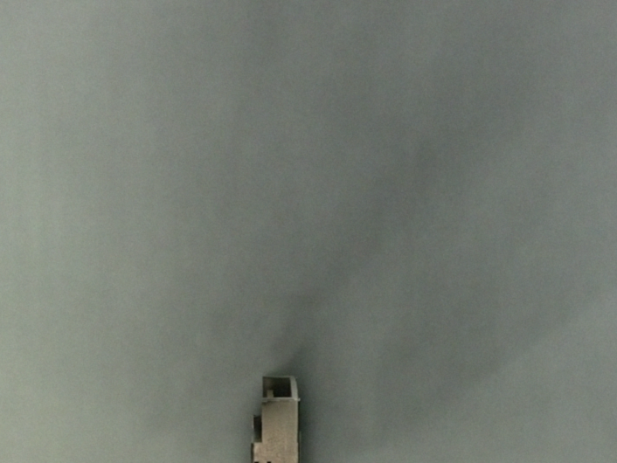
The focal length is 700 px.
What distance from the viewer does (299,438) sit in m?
0.118

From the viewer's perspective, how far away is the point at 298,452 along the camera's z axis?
0.386ft

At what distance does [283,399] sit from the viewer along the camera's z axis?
117 mm

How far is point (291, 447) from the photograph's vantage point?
11.8 cm

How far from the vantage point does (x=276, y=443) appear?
117mm

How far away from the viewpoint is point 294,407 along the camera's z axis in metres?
0.117

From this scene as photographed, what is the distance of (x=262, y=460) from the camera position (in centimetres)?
11.7

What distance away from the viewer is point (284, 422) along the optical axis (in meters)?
0.117
